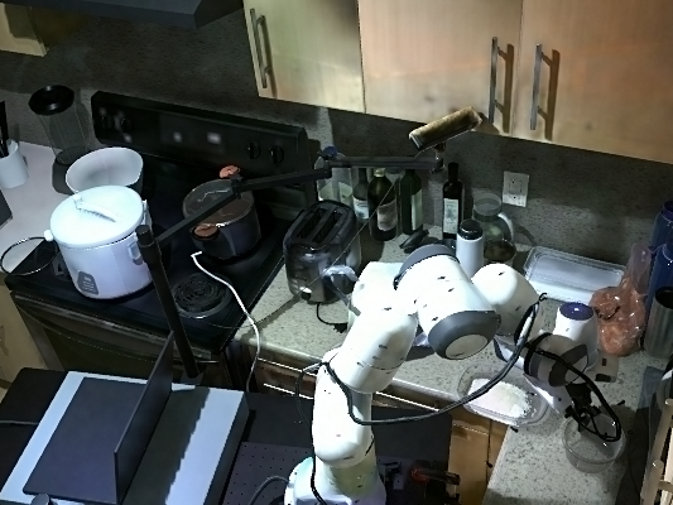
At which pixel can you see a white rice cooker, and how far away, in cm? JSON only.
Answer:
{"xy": [78, 231], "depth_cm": 215.8}

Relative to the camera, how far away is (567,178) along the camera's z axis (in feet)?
7.181

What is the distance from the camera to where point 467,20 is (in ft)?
5.499

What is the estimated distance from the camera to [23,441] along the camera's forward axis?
2040 mm

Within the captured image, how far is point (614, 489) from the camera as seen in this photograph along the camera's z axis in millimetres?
1787

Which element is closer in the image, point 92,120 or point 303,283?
point 303,283

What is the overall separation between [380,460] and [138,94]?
1.496 metres

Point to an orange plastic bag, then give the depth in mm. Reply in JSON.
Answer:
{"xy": [629, 323], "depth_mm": 2055}

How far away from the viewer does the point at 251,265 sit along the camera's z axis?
2387 mm

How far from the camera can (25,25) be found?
227.6 cm

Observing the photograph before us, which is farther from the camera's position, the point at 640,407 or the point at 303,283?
the point at 303,283

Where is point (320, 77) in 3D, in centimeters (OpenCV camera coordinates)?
(-4.0, -42.1, 192.8)

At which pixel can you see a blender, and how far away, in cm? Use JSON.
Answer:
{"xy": [63, 139], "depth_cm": 267.5}

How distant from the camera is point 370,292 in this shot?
208.8cm

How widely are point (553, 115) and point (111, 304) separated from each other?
52.68 inches

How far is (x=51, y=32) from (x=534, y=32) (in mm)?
1449

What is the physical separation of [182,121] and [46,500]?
1.385 meters

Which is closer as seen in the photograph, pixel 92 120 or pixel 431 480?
pixel 431 480

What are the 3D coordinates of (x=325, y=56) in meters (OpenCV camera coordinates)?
(-0.027, -0.462, 1.882)

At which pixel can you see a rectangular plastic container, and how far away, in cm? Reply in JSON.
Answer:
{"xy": [566, 268], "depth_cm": 230.3}

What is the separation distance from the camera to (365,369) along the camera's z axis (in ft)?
4.593
